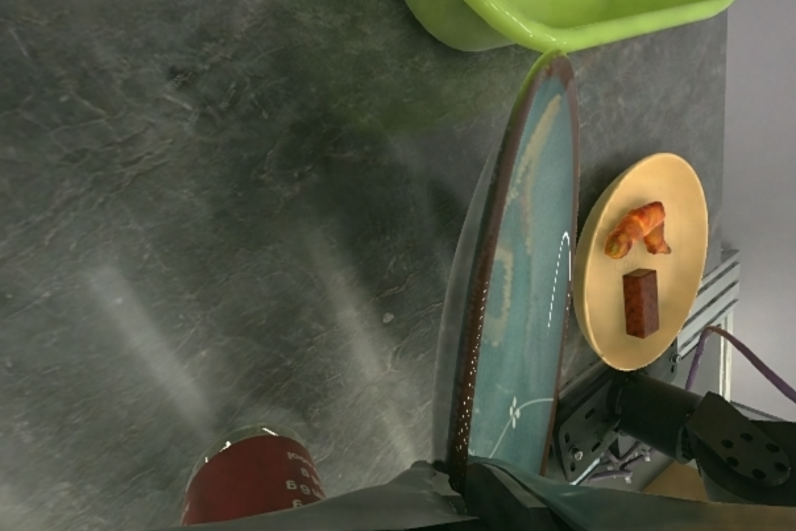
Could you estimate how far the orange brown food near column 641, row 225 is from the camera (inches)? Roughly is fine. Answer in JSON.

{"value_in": 12}

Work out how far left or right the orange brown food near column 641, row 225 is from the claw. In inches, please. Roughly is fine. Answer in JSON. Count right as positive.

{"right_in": 8}

